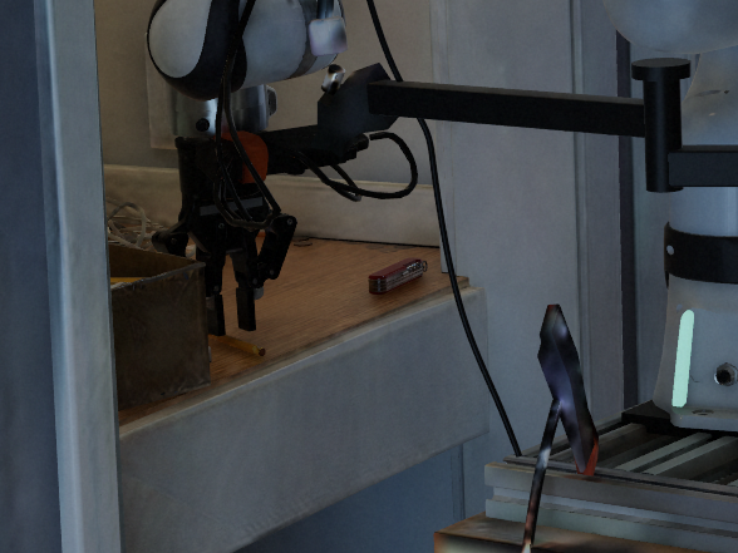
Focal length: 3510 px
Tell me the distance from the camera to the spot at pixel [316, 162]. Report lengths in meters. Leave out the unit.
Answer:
3.03
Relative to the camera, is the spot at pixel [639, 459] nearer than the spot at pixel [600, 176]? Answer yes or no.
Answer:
Yes
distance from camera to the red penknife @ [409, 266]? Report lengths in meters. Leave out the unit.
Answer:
3.33
